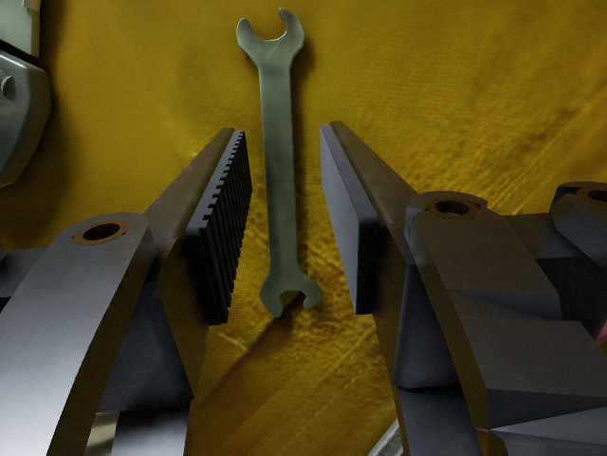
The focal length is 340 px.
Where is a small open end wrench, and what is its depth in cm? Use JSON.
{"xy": [285, 248], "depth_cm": 14.0}
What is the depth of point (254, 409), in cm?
16.4
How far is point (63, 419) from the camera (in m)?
0.021
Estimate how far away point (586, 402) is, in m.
0.020
